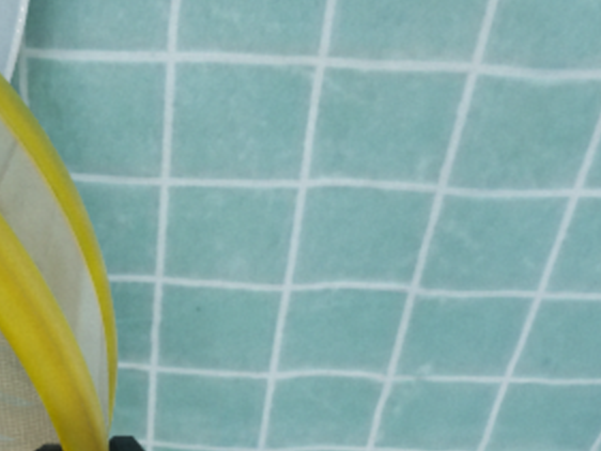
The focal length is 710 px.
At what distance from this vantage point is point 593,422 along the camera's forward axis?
1.057ft

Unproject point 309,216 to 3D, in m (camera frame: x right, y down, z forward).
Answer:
(0.001, -0.002, 0.257)

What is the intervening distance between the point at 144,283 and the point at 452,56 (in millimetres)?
124

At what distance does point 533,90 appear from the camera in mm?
254

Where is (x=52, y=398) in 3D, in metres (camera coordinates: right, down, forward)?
(-0.045, 0.032, 0.121)

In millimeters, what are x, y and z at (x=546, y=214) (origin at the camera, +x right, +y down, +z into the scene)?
(81, -2, 276)

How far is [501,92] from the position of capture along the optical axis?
25.2 centimetres

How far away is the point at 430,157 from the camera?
0.845 feet

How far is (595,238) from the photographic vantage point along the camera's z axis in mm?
285

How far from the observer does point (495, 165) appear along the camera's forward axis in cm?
26.3

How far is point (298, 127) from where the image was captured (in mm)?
245

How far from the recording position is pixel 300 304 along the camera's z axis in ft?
0.890

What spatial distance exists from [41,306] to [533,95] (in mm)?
185

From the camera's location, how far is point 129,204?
240 millimetres

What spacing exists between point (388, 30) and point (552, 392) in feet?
0.540
